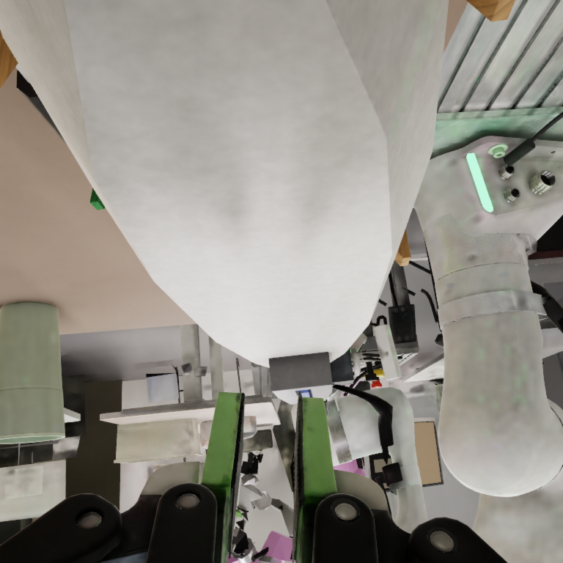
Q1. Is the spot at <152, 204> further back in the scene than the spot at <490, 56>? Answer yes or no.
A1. No.

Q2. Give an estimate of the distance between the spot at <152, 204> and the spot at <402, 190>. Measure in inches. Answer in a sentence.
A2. It's about 3.2 inches.

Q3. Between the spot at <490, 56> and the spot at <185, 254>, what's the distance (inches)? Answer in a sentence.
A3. I get 19.2 inches.

